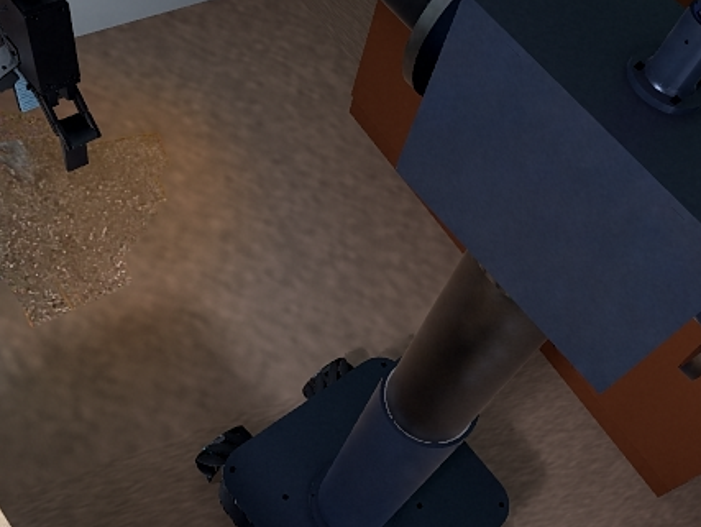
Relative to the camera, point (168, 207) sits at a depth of 2.3 metres.
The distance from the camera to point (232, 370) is 2.1 metres.
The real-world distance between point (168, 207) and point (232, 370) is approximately 0.5 metres.
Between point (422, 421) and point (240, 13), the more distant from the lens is point (240, 13).
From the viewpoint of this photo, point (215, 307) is 2.1 metres away.
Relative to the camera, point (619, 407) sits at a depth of 2.1 metres.
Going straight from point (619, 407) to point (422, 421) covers 1.1 metres.
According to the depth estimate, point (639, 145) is 0.6 metres from the camera.
